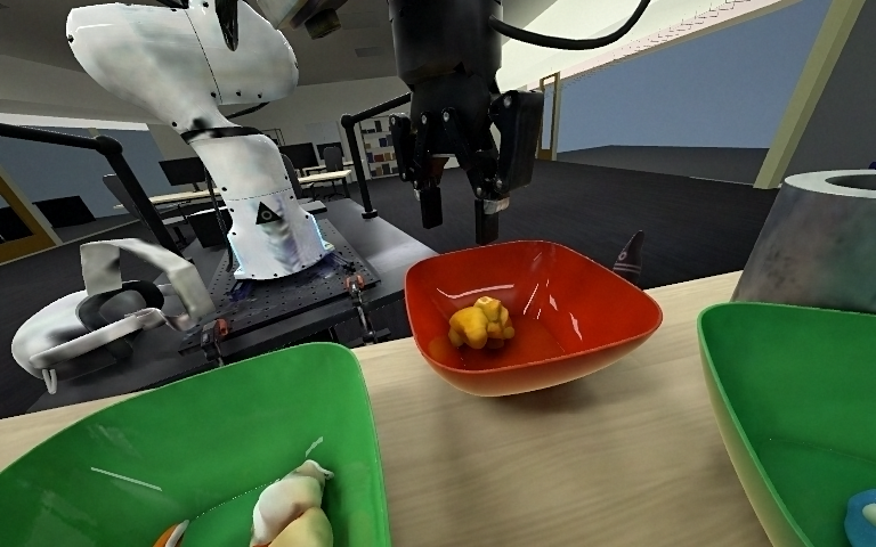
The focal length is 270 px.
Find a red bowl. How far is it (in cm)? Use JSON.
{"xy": [544, 278], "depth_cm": 33.7}
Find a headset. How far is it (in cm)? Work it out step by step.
Pixel: (100, 336)
Edge pixels: (81, 261), (126, 356)
Apparent size = √((126 − 81)² + (356 − 261)²) = 105 px
Actual size ≈ 13.8 cm
Distance from the camera = focal length × actual size / apparent size = 270 × 13.8 / 105 = 35.5 cm
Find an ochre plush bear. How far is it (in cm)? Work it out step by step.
Pixel: (473, 329)
Edge pixels: (449, 322), (512, 322)
Apparent size = 512 − 449 = 63 px
Actual size ≈ 6.7 cm
Distance from the camera = focal length × actual size / apparent size = 270 × 6.7 / 63 = 28.7 cm
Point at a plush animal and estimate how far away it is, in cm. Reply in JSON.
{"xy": [289, 512], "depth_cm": 15.3}
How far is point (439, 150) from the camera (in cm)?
21.8
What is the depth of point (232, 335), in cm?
41.0
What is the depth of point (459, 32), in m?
0.16
